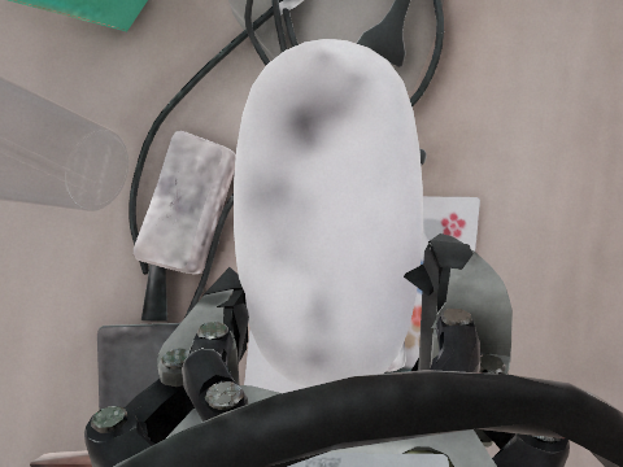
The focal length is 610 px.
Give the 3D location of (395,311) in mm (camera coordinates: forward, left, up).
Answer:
(182, -25, -24)

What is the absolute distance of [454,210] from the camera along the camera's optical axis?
1.148 feet

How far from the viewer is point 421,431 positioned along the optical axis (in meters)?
0.056

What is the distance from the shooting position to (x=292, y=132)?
17.3 cm

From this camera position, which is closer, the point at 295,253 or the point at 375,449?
the point at 375,449

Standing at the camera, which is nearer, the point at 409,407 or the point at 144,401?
the point at 409,407

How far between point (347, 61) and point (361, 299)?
0.069 meters

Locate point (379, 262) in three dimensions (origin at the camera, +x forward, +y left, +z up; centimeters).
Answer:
(17.7, -2.0, -0.9)

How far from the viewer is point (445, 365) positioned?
0.133 m

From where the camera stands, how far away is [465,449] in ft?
0.388

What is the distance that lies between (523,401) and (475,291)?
101mm

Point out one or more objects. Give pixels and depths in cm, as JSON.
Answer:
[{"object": "white computer mouse", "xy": [321, 205], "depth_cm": 17.5}, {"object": "clear container", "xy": [34, 149], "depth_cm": 38.7}]

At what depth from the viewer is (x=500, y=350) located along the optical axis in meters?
0.159

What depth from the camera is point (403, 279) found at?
181 mm

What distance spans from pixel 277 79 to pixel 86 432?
0.105 metres

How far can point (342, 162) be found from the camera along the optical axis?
0.173m

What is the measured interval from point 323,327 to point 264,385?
22.3 cm

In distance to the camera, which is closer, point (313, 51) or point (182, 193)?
point (313, 51)
